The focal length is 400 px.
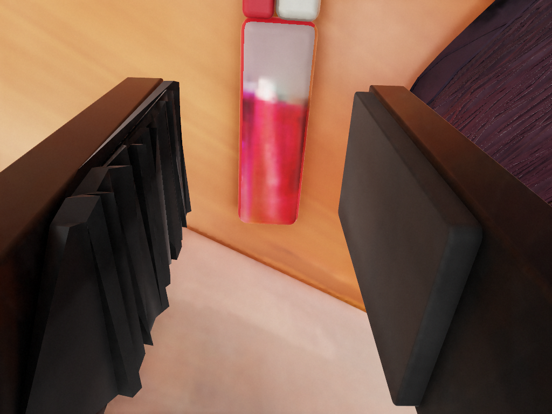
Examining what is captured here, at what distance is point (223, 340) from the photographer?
112 mm

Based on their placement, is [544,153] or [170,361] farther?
[544,153]

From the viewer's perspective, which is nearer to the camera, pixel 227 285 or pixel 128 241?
pixel 128 241

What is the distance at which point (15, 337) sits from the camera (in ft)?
0.10

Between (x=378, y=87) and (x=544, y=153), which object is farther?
(x=544, y=153)

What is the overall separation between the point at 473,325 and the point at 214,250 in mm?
115

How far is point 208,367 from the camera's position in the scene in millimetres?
101

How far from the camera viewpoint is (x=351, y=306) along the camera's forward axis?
16.7 cm

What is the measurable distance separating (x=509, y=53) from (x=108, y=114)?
104 mm

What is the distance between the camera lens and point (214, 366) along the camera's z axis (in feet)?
0.34

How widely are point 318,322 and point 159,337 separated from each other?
0.06 meters

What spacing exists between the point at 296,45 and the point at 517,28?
2.27 inches

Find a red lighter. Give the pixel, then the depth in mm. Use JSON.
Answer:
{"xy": [284, 110], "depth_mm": 117}

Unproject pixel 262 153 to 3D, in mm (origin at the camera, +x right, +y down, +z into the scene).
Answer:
(-4, -17, 124)

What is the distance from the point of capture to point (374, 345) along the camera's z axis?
0.502 ft

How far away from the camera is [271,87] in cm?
11.3

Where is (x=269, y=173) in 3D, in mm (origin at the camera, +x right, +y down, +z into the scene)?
(-2, -11, 127)

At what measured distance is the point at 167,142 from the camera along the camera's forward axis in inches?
2.52
